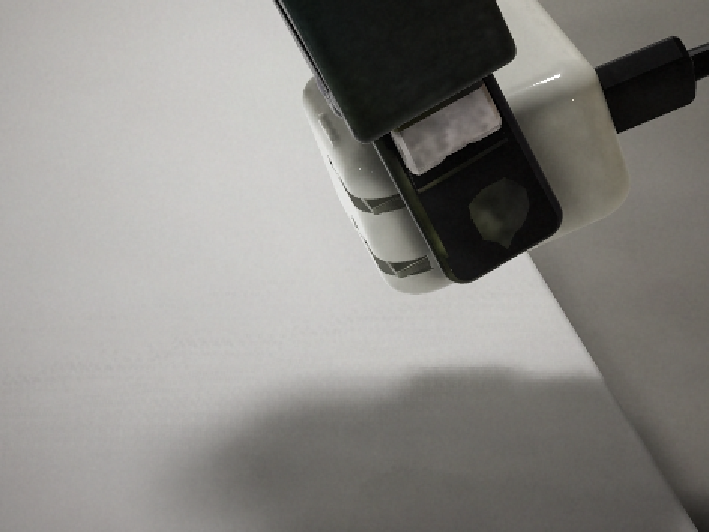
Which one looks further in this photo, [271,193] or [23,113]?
[23,113]

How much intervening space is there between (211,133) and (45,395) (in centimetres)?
10.3

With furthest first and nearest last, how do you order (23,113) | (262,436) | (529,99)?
(23,113) > (262,436) > (529,99)

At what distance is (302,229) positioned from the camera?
52.8 cm

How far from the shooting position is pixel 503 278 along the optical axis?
507 mm

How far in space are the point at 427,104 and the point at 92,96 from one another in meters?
0.208

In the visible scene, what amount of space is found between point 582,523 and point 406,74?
0.094 meters

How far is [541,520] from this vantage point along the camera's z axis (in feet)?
1.439

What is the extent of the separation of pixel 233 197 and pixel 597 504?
13.0 centimetres

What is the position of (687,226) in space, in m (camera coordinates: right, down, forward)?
(0.067, -0.008, 0.534)

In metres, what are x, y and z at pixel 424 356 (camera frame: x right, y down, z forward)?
(0.013, 0.017, 0.485)

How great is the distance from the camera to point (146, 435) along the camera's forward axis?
18.39 inches

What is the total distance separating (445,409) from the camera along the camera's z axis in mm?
469

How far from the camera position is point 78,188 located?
54.7 centimetres

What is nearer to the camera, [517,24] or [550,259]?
[517,24]

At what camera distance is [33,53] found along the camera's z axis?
60.4 centimetres

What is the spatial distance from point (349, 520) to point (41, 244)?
11.6 cm

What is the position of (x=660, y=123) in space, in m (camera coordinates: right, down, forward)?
(0.066, -0.031, 0.573)

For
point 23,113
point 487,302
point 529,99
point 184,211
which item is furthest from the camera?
point 23,113

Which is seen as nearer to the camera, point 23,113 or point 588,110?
point 588,110

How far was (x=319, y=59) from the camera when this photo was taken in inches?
14.71

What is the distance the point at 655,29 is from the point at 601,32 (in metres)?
0.012

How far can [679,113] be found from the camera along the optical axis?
1.892ft
